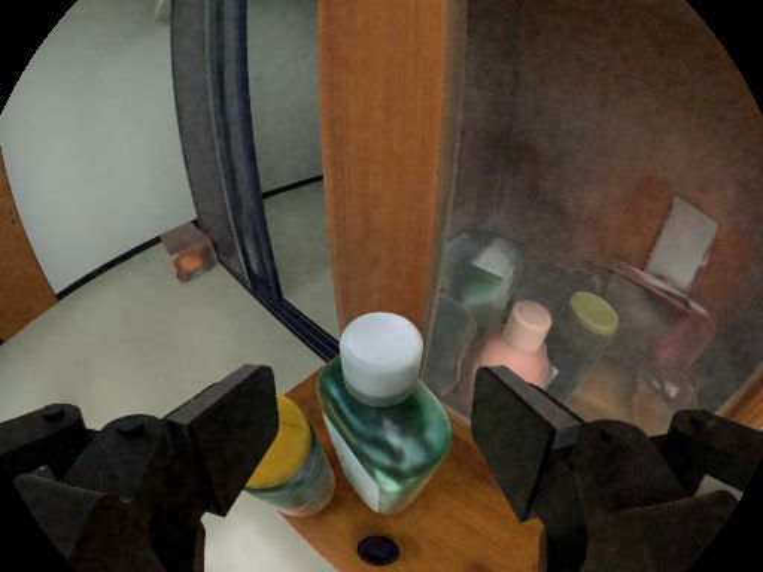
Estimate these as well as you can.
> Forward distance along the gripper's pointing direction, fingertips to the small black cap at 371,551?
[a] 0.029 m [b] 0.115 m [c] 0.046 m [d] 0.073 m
d
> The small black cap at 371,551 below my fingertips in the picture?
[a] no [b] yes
b
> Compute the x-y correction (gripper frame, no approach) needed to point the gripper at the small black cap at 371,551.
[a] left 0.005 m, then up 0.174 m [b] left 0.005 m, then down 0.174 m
b
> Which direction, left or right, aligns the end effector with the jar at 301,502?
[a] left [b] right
a
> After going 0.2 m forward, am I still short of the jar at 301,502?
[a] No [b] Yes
a
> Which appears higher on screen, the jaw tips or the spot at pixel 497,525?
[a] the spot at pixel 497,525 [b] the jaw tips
b
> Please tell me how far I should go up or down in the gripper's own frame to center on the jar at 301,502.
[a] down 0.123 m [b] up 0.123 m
a
